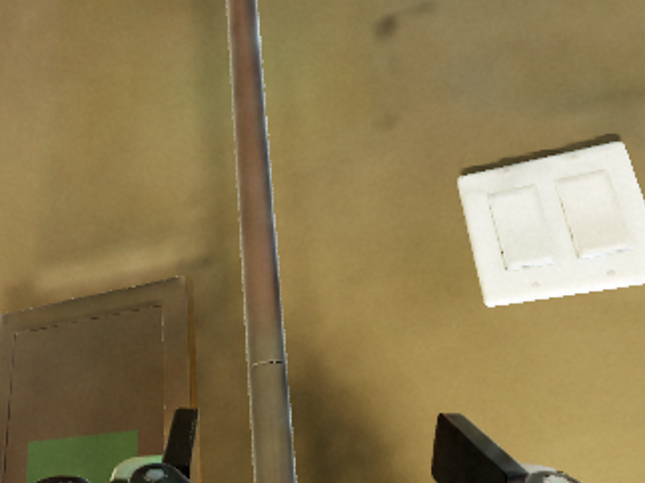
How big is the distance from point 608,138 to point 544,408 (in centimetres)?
21.5

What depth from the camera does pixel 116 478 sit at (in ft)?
0.352

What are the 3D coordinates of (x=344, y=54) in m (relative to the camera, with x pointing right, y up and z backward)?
(0.012, 0.175, -0.554)

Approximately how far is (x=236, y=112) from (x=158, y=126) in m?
0.291

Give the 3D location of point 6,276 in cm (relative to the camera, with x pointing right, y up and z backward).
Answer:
(-34.8, -3.5, -51.8)

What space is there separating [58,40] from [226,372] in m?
0.499

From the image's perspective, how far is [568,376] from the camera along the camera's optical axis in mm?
398

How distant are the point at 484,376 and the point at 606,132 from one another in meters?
0.212

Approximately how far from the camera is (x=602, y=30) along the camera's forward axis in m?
0.512

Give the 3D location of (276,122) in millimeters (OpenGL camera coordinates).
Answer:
(-51, 113, -536)

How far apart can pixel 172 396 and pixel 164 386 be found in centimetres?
1.2

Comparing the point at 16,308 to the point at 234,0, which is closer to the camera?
the point at 234,0

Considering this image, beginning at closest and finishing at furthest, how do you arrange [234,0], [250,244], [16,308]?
[250,244] < [234,0] < [16,308]

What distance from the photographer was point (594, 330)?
40.9 centimetres

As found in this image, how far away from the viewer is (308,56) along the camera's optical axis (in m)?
0.562

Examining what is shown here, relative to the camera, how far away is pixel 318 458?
394mm

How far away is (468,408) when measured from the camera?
397 mm

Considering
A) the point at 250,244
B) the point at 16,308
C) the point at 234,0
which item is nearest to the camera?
the point at 250,244

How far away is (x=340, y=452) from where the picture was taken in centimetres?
39.4

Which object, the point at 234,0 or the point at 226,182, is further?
the point at 226,182

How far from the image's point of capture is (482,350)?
0.414 metres

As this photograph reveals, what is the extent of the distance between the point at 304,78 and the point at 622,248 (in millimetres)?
309

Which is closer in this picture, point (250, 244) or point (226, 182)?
point (250, 244)
